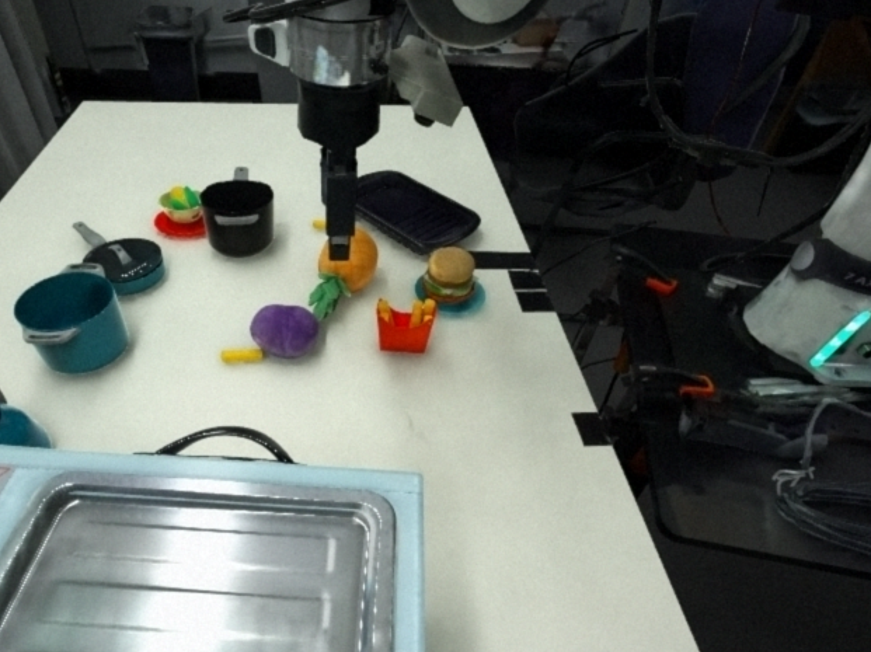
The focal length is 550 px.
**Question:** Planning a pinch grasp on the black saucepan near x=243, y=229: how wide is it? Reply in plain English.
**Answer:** A gripper closing on the black saucepan near x=243, y=229 needs an opening of about 108 millimetres.

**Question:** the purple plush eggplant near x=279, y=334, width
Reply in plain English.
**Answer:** Side to side, the width of the purple plush eggplant near x=279, y=334 is about 87 millimetres.

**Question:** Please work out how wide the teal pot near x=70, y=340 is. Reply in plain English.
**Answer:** To grasp the teal pot near x=70, y=340, the gripper must open about 109 millimetres.

